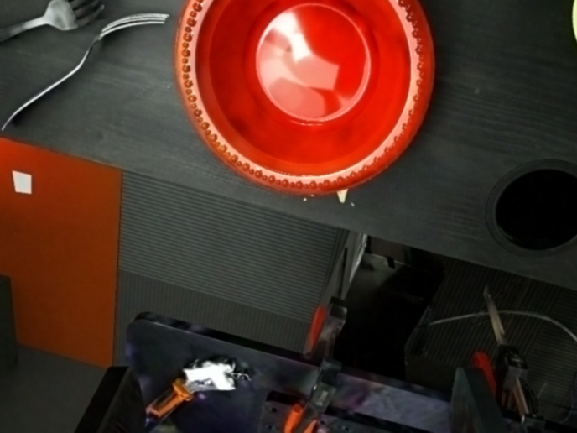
Operator: Give me the in-plane correction for aiming the gripper at the point at column 192, row 69.
Robot: 8.4 centimetres left / 3.9 centimetres up
Operator: How much lateral travel brings the tool tip in line with the silver utensil seen at column 104, row 32?
Robot: 15.7 centimetres left
Operator: how much the gripper must go left-right, up-down and front-back for touching the red bowl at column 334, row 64?
Robot: 1.6 centimetres right / 3.6 centimetres up / 26.1 centimetres forward
Operator: In the camera on the hand, the silver fork seen at column 59, row 10 is how much up or down from the gripper center line?
Robot: 7.2 centimetres up
Operator: Please estimate how far the silver fork seen at column 59, row 10 lies ahead of the gripper tips along its pointing axis.
Robot: About 29.5 centimetres
